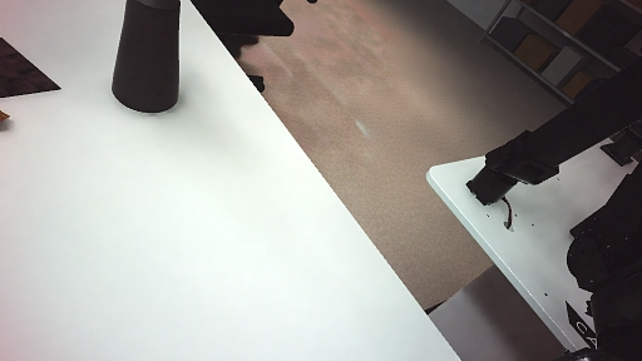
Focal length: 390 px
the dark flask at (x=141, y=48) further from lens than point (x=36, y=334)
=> Yes
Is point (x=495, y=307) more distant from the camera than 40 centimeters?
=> Yes
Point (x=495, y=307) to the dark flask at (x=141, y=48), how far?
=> It comes to 81.3 centimeters.
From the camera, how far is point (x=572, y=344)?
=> It's 56.1 centimeters away.
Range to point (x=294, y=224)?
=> The depth is 51.3 centimeters.
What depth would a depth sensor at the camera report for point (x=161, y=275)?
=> It's 40.0 centimeters away.
